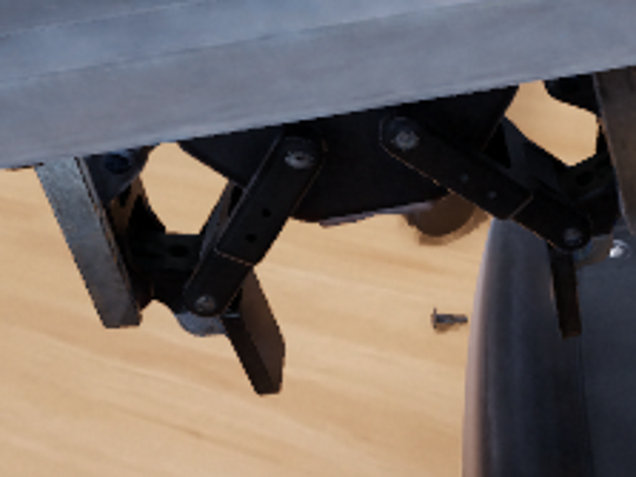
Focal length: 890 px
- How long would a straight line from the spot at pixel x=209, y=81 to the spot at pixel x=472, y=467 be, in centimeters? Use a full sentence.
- Taking depth into account, the spot at pixel x=209, y=81 and the spot at pixel x=472, y=467 are 26.7 cm apart.
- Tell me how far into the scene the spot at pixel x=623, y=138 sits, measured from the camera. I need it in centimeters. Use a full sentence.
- The distance between the lens and the spot at pixel x=623, y=138 is 20.6 cm.
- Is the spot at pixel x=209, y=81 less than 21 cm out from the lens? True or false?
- True
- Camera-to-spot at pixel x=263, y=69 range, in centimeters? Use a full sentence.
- From the look of it, the spot at pixel x=263, y=69 is 10.7 cm from the camera.
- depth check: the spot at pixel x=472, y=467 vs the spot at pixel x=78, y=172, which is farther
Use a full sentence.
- Depth comparison of the spot at pixel x=472, y=467 and the spot at pixel x=78, y=172: the farther is the spot at pixel x=472, y=467.
